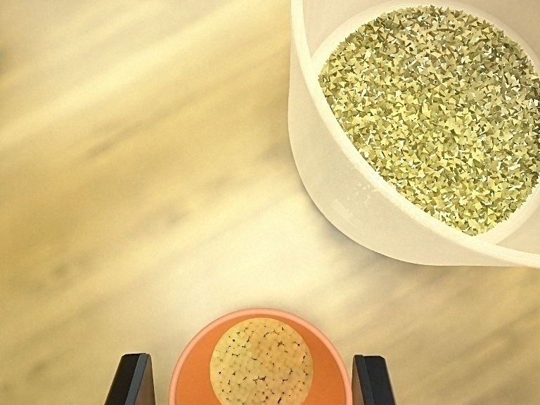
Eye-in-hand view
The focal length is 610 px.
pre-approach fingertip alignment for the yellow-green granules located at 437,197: 5.3 centimeters to the right and 2.8 centimeters up.
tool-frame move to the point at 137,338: 3.7 centimeters to the left, 1.6 centimeters down and 4.2 centimeters forward.
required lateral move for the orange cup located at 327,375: Right.
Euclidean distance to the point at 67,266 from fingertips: 7.9 centimeters.
